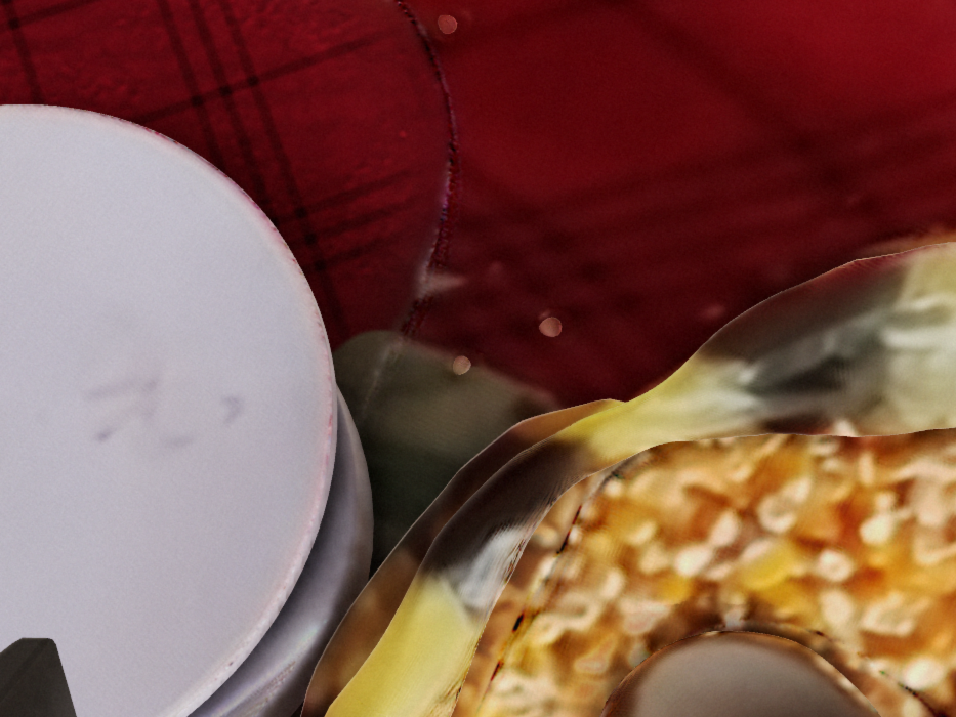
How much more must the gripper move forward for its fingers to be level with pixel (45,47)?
9.8in
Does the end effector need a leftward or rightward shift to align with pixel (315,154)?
left
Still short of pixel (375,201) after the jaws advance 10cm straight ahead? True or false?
true
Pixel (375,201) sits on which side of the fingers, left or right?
left
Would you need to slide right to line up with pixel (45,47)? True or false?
false
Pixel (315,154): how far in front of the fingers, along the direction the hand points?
8.9in
